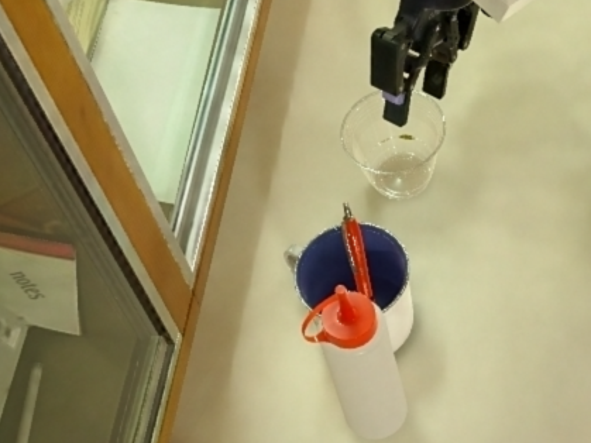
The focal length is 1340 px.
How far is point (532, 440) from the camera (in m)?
1.10
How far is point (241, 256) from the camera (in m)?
1.24
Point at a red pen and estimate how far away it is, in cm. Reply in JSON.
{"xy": [357, 260], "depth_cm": 112.9}
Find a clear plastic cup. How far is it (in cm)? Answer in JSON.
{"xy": [394, 153], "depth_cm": 127.7}
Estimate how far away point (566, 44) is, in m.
1.32
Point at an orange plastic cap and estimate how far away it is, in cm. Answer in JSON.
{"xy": [339, 315], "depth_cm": 99.4}
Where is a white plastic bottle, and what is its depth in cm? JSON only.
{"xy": [378, 384], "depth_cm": 104.2}
